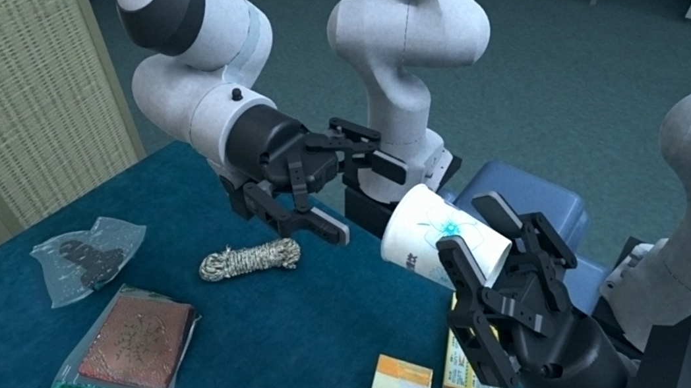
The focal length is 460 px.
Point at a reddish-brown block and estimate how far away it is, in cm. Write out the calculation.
Pixel: (113, 350)
Edges: (80, 340), (176, 375)
Apparent span = √((176 − 80)² + (375 − 340)²) = 102 px
Actual span ≈ 16.4 cm
Depth = focal length × actual span / apparent span = 460 × 16.4 / 102 = 74.0 cm
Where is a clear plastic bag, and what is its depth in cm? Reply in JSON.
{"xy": [109, 243], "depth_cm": 86.5}
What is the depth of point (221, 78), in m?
0.504
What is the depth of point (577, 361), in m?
0.327
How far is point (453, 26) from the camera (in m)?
0.691
